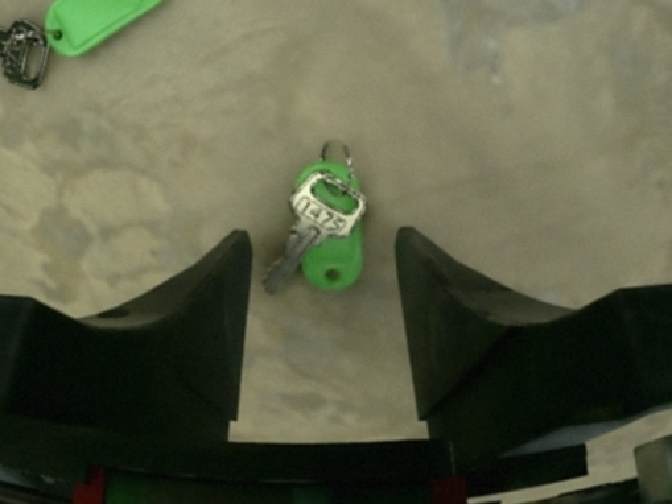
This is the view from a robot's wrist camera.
is the camera less than 200 mm away from the point at x=486, y=5 yes
Checking: how far is the point at x=190, y=272 from my camera right now? Tell me briefly. Looks like 108 mm.
Which is the far one, the point at x=345, y=268 or the point at x=433, y=426? Tell me briefly. The point at x=345, y=268, it's more distant.
dist the point at x=433, y=426 to the point at x=288, y=284? Tell me briefly. The distance is about 80 mm.
